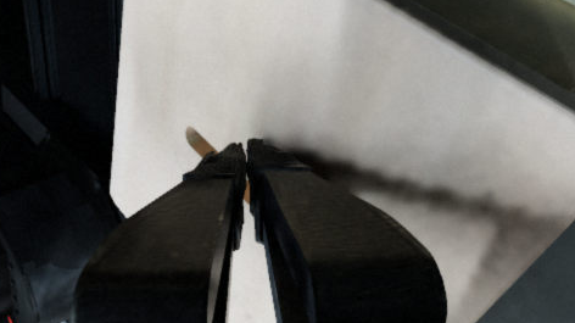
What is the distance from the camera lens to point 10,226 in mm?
401

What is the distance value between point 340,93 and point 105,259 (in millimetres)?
68

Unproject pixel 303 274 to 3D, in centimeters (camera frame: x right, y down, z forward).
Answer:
(0.2, 1.8, 7.9)

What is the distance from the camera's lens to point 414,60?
0.345ft

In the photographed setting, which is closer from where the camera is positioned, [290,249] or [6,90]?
[290,249]

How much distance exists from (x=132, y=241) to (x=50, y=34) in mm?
474

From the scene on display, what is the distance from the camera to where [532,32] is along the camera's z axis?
5.49 inches

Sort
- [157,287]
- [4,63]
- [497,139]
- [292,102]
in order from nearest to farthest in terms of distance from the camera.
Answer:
1. [157,287]
2. [497,139]
3. [292,102]
4. [4,63]

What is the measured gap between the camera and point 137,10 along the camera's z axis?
0.170 meters

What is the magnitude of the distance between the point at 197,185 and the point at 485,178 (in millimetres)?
60

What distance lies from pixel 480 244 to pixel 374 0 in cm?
5.6

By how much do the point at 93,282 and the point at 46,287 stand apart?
382 mm

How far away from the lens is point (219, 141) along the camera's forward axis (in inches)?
6.34

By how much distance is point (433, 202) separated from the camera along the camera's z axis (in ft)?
0.371

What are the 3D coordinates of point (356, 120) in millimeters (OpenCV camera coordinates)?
(16, -10, 120)

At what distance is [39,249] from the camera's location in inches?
15.83

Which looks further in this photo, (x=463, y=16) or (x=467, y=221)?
(x=463, y=16)

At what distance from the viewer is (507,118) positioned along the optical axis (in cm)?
9.6

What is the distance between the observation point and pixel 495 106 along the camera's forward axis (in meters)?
0.097

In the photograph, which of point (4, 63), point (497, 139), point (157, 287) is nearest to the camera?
point (157, 287)

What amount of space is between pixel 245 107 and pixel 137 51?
2.29 inches

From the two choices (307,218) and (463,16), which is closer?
(307,218)

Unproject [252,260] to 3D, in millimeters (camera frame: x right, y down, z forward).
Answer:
(-12, 33, 169)
